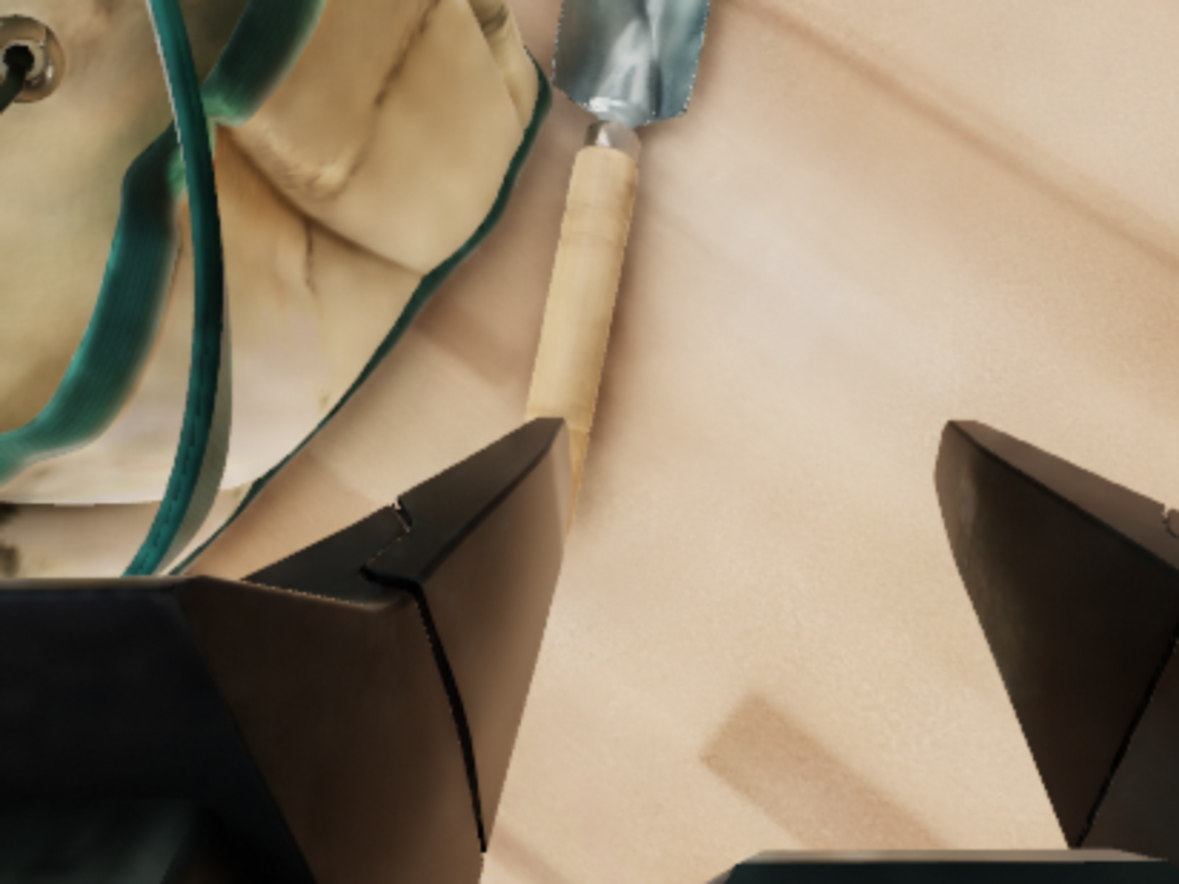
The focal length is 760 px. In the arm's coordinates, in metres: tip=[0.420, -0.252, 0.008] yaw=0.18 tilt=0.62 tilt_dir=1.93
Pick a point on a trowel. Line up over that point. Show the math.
Trowel: pixel (639, 10)
Where the gripper would land: (768, 484)
Error right in the image ≈ -0.033 m
Error up in the image ≈ 0.125 m
Image right, in the arm's axes = (cos(yaw), sin(yaw)) = (cos(0.18), sin(0.18)) = (0.984, 0.179)
Image up, in the arm's axes = (-sin(yaw), cos(yaw)) = (-0.179, 0.984)
Move = error right · image right + error up · image up = -0.033 · (0.984, 0.179) + 0.125 · (-0.179, 0.984) = (-0.055, 0.117) m
Target = tip + move = (0.420, -0.252) + (-0.055, 0.117) = (0.365, -0.135) m
Distance to move = √((-0.055)² + 0.117²) = 0.129 m
Lined up before moving (within 0.02 m)? 0.129 ≥ 0.02, so no
